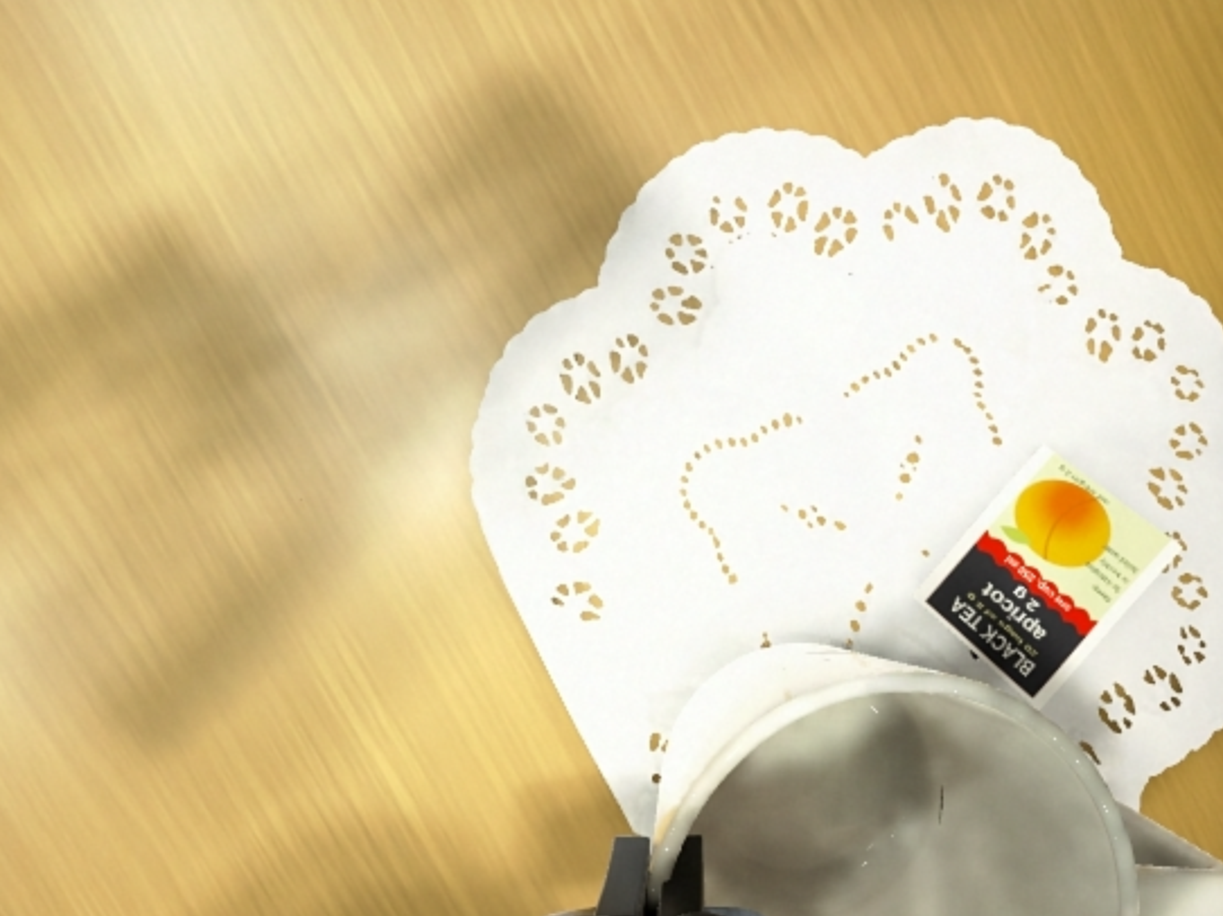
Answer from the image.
The tea packet at <1057, 531> width?
=> 64 mm.
